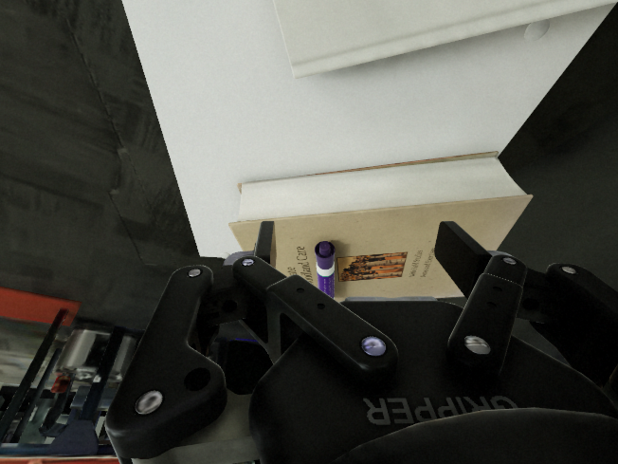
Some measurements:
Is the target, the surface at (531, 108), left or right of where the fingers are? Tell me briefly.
Right, no doubt.
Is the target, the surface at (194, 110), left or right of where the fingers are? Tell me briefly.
Left, no doubt.
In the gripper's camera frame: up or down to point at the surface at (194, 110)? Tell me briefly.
Looks like up.
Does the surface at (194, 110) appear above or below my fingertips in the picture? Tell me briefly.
In the picture, the surface at (194, 110) is above the fingertips.
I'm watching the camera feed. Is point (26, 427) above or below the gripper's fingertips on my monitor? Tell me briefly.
In the frame, point (26, 427) is below the gripper's fingertips.
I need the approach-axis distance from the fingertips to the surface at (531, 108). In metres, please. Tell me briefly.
About 0.090 metres, forward only.
